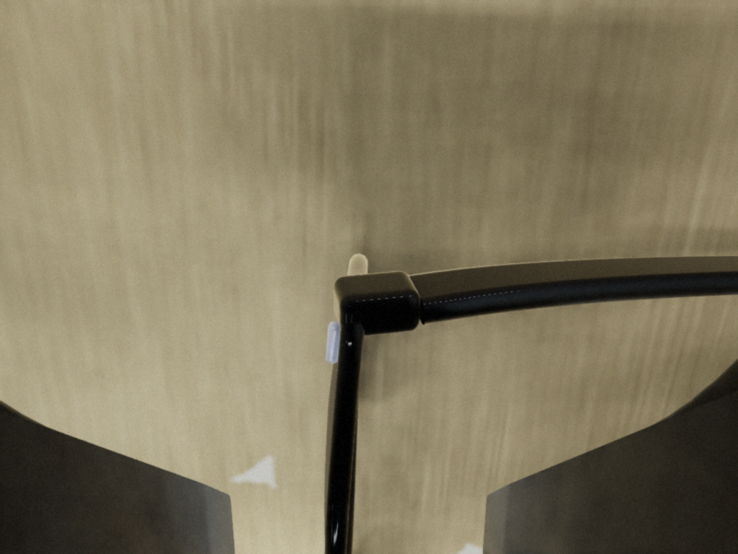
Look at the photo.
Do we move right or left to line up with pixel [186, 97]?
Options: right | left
left
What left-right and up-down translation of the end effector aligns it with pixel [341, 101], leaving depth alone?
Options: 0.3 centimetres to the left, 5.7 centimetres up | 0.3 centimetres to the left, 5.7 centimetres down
0.3 centimetres to the left, 5.7 centimetres up
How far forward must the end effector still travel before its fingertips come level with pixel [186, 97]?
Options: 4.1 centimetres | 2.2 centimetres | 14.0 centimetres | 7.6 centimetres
4.1 centimetres
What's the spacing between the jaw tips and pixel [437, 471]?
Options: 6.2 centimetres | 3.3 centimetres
6.2 centimetres
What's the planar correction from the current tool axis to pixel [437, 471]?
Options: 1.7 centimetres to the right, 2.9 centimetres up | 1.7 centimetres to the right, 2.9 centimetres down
1.7 centimetres to the right, 2.9 centimetres down
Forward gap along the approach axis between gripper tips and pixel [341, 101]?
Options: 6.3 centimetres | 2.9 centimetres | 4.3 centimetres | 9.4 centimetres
4.3 centimetres
